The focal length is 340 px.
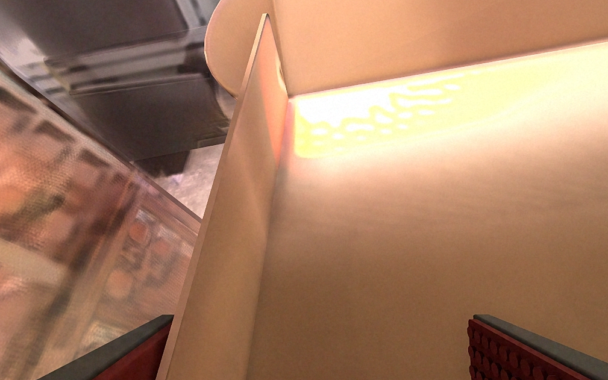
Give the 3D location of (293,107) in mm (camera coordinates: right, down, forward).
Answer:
(-8, -61, 251)

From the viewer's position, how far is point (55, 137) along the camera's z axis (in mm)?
190

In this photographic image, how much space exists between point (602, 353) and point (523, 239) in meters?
0.048

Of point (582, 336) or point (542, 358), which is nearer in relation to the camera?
point (542, 358)

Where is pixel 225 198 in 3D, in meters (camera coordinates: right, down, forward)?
(-0.026, 0.003, 0.113)

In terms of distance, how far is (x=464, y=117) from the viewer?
0.205 m

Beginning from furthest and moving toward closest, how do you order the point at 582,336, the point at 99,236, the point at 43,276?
the point at 99,236 > the point at 43,276 > the point at 582,336

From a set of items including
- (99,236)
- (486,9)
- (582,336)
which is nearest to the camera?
(582,336)

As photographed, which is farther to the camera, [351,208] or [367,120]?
[367,120]

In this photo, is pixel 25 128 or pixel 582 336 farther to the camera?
pixel 25 128

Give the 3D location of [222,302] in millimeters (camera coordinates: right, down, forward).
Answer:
(-26, 36, 110)

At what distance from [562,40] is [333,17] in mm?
148

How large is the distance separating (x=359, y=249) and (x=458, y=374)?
64 mm

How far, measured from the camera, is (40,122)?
185mm

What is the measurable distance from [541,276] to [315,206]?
0.351 ft

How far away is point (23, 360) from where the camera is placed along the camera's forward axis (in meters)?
0.143

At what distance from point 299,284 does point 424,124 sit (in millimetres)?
125

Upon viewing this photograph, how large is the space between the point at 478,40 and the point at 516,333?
0.209 meters

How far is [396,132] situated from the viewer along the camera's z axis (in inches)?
8.29

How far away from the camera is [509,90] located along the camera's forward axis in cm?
21.0

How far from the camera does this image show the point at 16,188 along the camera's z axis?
16.3 cm

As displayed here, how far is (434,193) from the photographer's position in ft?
0.583

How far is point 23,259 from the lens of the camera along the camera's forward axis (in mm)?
155
